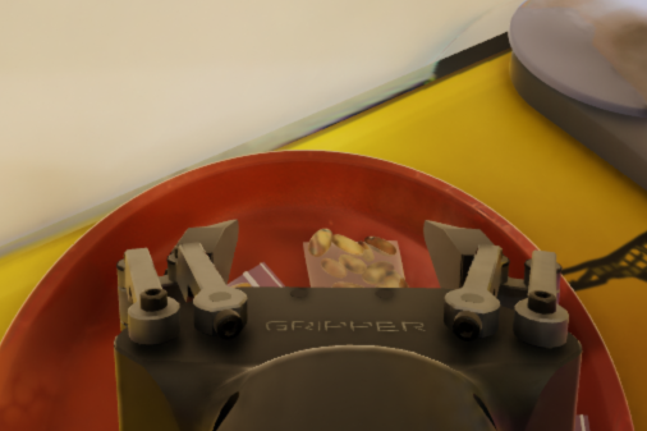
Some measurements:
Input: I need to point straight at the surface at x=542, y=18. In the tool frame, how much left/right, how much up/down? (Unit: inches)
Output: 6.1 right, then 3.4 up
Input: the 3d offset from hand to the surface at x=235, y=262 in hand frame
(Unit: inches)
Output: 1.8 left, then 1.6 down, then 2.4 forward
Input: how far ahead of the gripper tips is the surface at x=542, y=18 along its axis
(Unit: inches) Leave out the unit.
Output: 8.0
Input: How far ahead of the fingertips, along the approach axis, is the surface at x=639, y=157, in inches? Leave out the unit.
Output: 4.0
